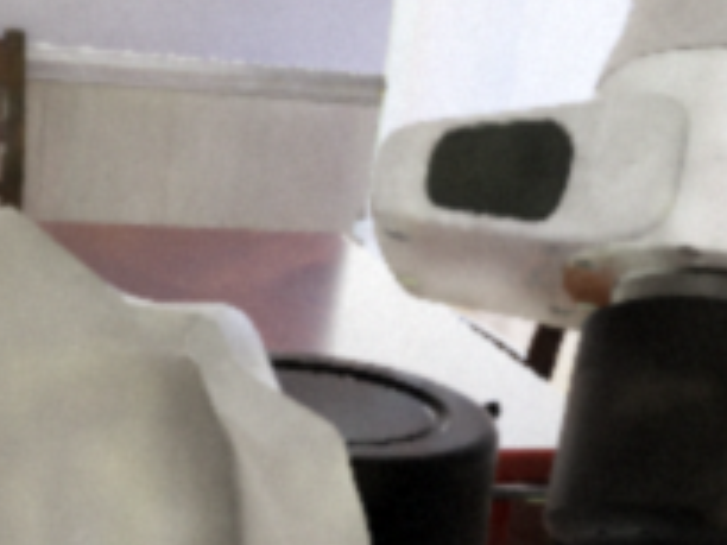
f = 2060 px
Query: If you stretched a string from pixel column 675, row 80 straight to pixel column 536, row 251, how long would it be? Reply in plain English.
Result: The real-world distance between pixel column 675, row 80 and pixel column 536, row 251 is approximately 0.047m.
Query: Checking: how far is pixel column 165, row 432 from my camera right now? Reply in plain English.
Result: Looking through the camera, pixel column 165, row 432 is about 0.159m away.
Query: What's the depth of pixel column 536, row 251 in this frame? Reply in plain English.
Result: The estimated depth of pixel column 536, row 251 from the camera is 0.447m.
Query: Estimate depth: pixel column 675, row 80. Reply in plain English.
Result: Pixel column 675, row 80 lies at roughly 0.440m from the camera.
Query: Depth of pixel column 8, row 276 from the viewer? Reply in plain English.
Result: The depth of pixel column 8, row 276 is 0.156m.
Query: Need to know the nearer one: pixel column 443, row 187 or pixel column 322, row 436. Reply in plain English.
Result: The nearer to the camera, of pixel column 443, row 187 and pixel column 322, row 436, is pixel column 322, row 436.
